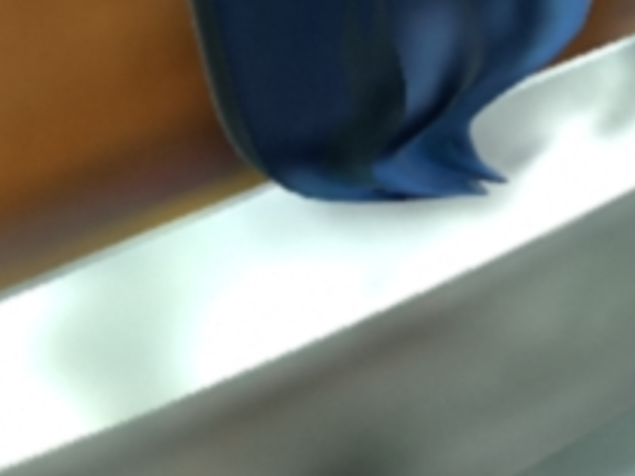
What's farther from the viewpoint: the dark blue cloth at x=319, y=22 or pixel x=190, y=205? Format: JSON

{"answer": "pixel x=190, y=205"}

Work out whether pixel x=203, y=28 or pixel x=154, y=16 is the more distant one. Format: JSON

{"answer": "pixel x=154, y=16"}

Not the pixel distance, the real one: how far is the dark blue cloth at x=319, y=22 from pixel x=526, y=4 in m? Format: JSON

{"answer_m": 0.039}

